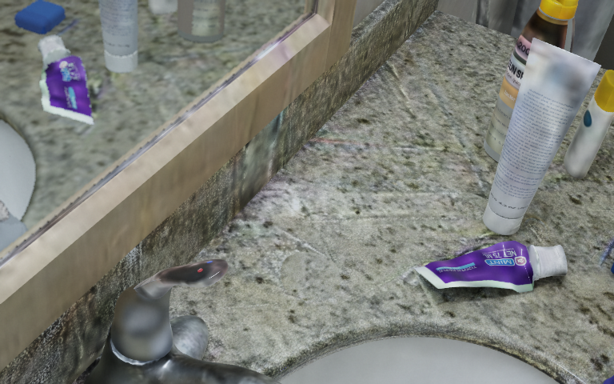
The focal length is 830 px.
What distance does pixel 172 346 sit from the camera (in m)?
0.58

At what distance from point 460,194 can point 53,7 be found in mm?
498

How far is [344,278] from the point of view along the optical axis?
0.73 meters

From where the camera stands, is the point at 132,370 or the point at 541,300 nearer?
the point at 132,370

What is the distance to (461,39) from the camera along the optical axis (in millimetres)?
1092

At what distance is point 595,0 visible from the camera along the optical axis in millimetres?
1569

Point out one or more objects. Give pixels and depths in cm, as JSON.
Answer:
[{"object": "small bottle", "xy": [578, 167], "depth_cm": 87.5}, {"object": "faucet", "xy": [145, 316], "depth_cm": 54.5}]

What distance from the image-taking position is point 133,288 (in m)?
0.55

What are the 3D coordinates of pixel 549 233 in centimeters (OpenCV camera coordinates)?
(23.8, 4.0, 81.2)

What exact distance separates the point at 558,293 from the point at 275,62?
32.8 cm

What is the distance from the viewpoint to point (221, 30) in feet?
2.09

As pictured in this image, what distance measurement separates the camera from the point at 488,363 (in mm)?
730

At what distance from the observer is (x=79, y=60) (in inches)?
19.38

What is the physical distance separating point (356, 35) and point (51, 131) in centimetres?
47.6

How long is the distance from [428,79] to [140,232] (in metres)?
0.51

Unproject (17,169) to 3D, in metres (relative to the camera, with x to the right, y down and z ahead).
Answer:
(-0.168, -0.013, 0.481)

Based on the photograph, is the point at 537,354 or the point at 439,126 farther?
the point at 439,126

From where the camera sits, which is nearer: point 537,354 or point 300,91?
point 537,354
